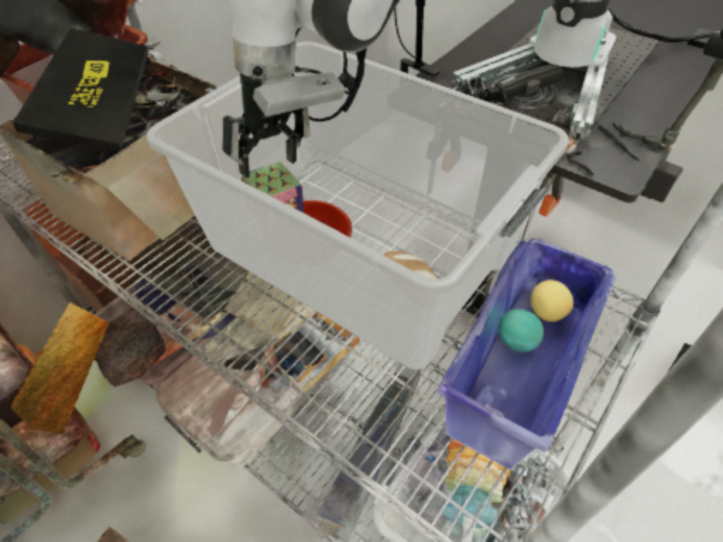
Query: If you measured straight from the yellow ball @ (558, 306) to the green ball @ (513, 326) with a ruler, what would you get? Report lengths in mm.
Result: 84 mm
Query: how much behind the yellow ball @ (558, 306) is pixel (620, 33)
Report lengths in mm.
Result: 615 mm
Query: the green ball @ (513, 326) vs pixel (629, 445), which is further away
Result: The green ball @ (513, 326)
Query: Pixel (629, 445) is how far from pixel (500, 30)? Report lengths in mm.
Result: 1421 mm
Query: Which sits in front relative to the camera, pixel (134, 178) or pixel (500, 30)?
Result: Pixel (134, 178)
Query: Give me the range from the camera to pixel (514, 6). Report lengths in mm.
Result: 1579 mm
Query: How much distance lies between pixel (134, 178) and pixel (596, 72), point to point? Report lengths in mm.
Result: 1057 mm
